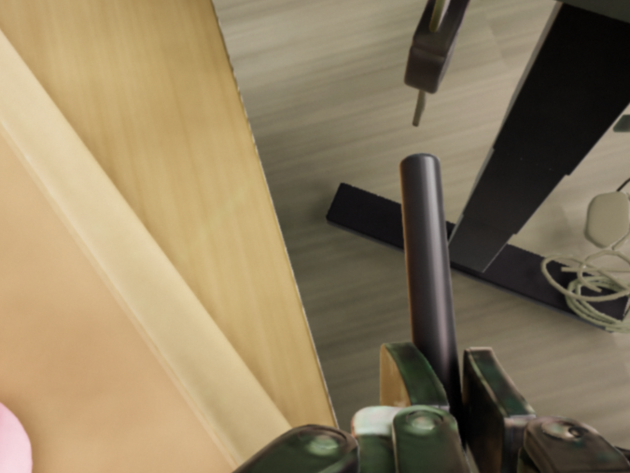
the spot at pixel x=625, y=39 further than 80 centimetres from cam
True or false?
False.
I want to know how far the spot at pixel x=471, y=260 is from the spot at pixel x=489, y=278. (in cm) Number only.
5.9
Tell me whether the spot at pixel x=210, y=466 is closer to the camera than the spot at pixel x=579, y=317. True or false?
True.
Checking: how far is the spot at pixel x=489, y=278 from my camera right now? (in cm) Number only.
114.1
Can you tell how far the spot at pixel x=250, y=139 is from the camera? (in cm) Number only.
49.4
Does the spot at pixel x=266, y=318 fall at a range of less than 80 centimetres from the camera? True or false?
True.
